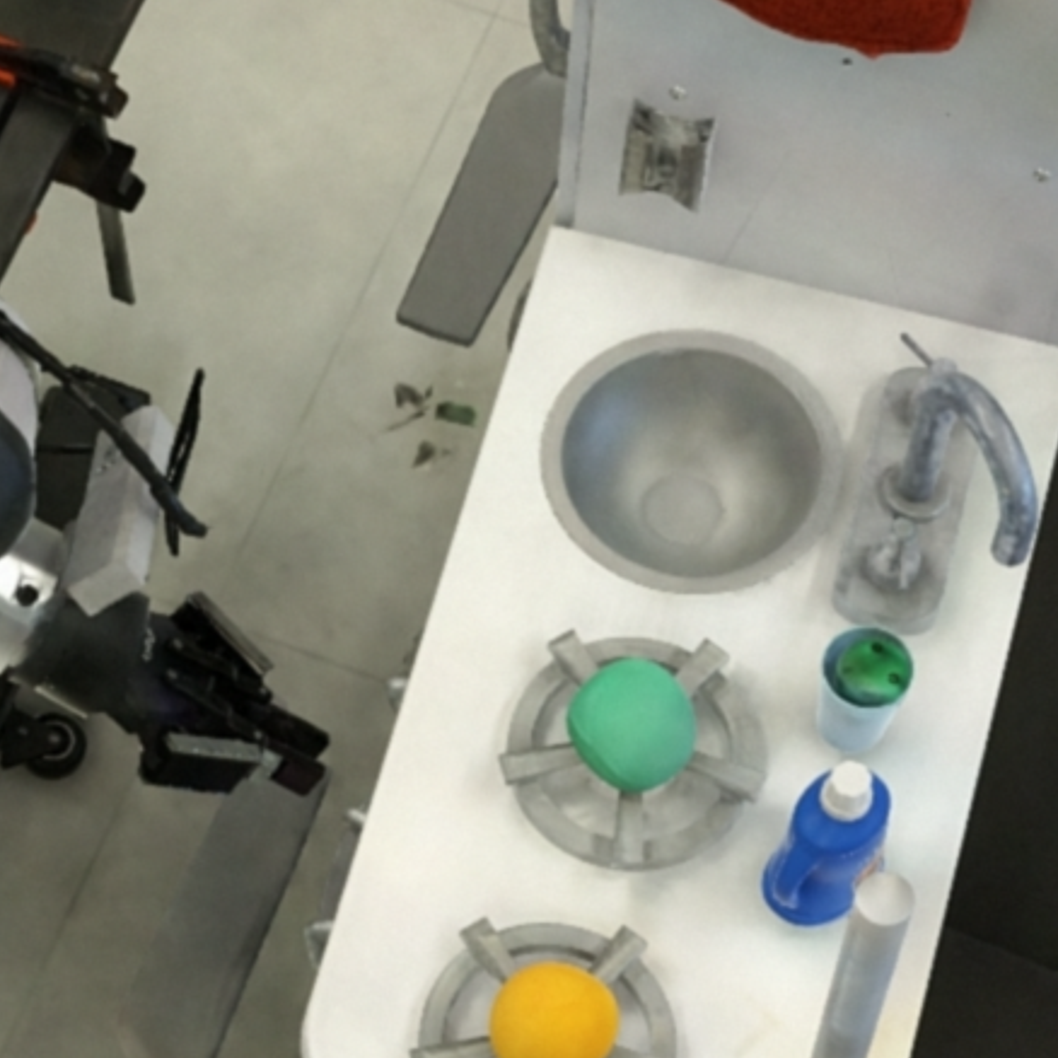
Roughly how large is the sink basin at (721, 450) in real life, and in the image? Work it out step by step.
Real size: about 16.5 cm
Edge pixels: (539, 461), (843, 461)
Size in the image = 843 - 539 = 304 px
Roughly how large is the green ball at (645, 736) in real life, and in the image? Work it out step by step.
Real size: about 6.7 cm
Edge pixels: (588, 678), (679, 770)
Size in the image = sqrt((679 - 588)^2 + (770 - 678)^2) = 129 px
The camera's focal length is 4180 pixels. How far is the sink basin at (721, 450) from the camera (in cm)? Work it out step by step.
Distance = focal length * real size / size in the image = 4180 * 16.5 / 304 = 226.9 cm
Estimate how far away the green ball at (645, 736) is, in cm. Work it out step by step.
Distance = focal length * real size / size in the image = 4180 * 6.7 / 129 = 217.1 cm
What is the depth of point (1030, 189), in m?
2.185
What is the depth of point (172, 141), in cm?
341.5
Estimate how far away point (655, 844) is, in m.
2.176
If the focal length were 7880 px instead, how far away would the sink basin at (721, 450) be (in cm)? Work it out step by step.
Distance = focal length * real size / size in the image = 7880 * 16.5 / 304 = 427.7 cm
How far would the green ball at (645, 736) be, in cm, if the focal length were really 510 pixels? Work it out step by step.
Distance = focal length * real size / size in the image = 510 * 6.7 / 129 = 26.5 cm
